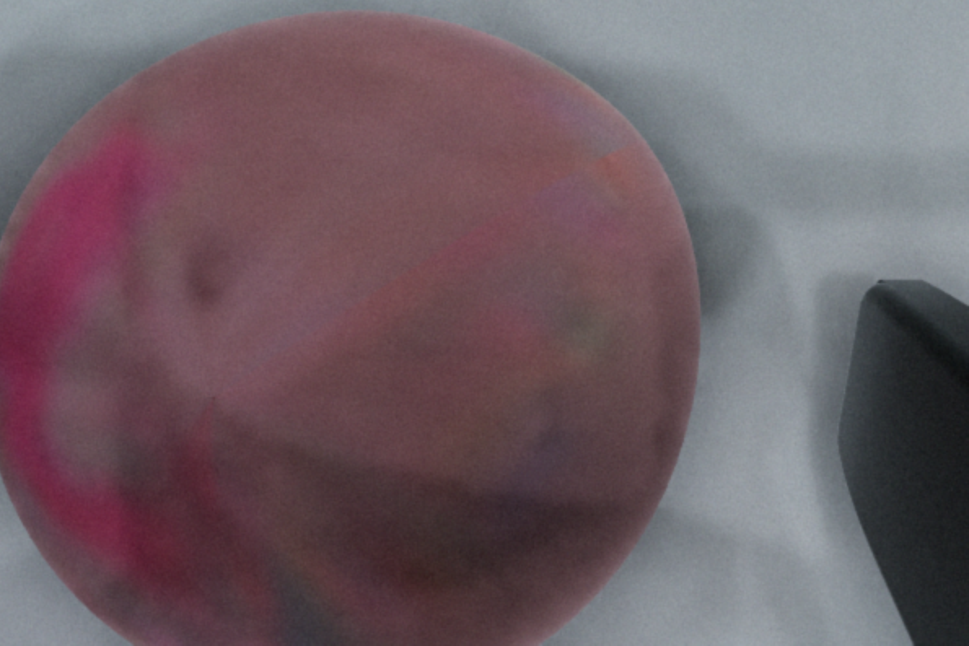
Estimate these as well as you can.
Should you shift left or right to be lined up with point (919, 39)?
Right
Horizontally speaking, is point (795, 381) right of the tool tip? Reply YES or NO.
YES
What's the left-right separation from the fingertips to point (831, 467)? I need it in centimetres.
Right by 5.3 cm
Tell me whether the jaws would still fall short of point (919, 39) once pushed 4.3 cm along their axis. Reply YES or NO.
NO
